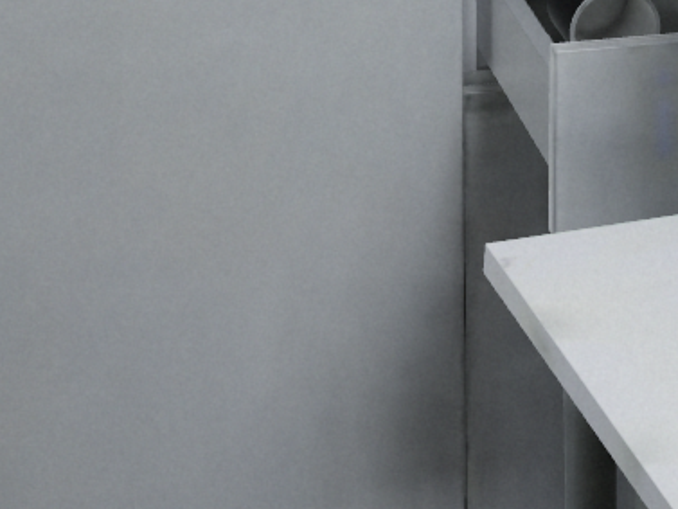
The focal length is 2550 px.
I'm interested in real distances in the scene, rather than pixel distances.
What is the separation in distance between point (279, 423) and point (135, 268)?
0.688 ft

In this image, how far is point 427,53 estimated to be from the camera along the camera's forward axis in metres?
2.213

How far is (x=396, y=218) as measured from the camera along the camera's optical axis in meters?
2.277

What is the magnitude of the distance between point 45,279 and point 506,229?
0.414 m

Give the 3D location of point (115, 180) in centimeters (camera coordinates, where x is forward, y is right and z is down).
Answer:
(221.7, -19.3, -6.4)

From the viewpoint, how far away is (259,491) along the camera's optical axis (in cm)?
237.5

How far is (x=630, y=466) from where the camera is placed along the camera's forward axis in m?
1.530

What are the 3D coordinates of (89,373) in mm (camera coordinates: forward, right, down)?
(2293, -223, 106)

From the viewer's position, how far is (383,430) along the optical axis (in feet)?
7.772

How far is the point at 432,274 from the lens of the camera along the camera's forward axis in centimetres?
230.7

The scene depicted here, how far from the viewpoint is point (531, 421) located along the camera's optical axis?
7.854 ft

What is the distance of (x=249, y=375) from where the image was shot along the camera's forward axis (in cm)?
232.0

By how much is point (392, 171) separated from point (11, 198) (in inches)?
13.15

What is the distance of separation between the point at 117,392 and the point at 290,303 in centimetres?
17.5
